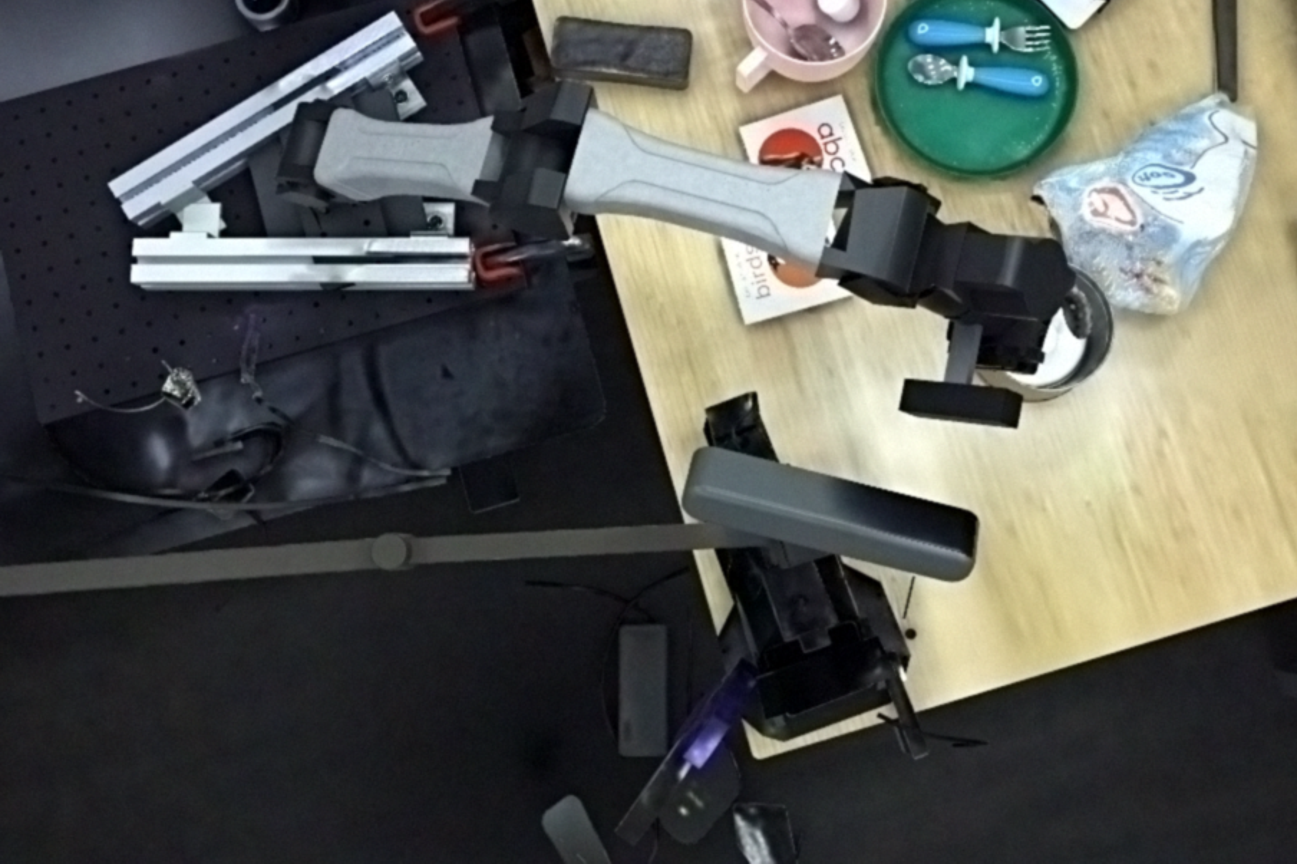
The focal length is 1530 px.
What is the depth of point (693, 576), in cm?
208.1
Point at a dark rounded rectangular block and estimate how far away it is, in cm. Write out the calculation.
Position in the image: (578, 45)
Edges: (551, 46), (692, 61)
Span in pixels = sqrt((692 - 551)**2 + (61 - 46)**2) = 142 px
Real span ~ 12.9 cm
Distance from the camera = focal length * real span / span in pixels = 1530 * 12.9 / 142 = 139.0 cm
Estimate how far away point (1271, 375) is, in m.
1.370
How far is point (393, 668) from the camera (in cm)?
206.0
